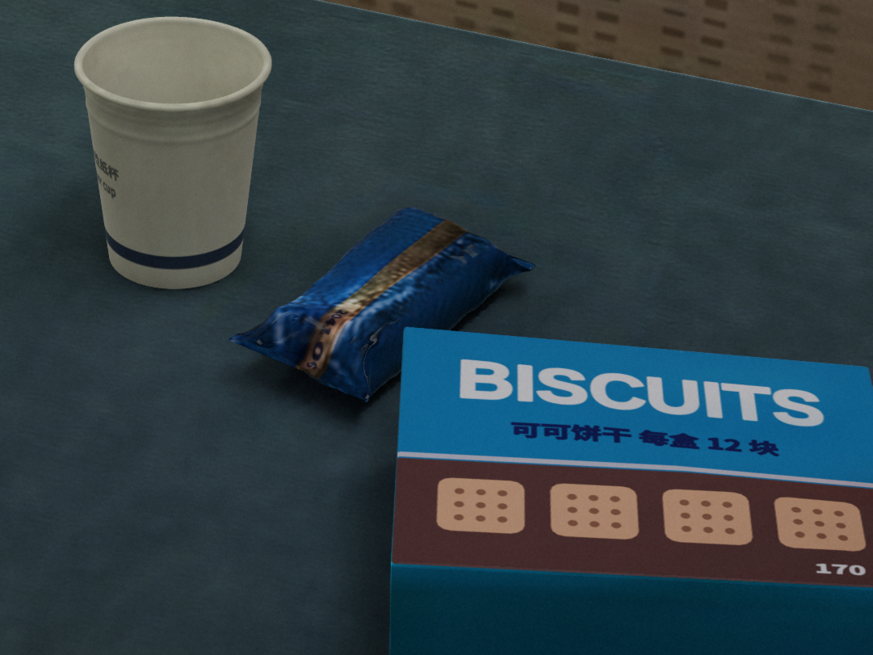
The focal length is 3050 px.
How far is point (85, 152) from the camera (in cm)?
125.0
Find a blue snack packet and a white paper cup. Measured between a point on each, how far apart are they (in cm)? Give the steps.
Blue snack packet: at (361, 331), depth ~ 109.4 cm
White paper cup: at (189, 80), depth ~ 118.0 cm
Offset across the image ~ 11.9 cm
Depth offset = 118.0 - 109.4 = 8.6 cm
Total distance = sqrt(offset across the image**2 + depth offset**2) = sqrt(11.9**2 + 8.6**2) = 14.7 cm
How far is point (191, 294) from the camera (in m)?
1.163
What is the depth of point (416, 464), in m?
0.978
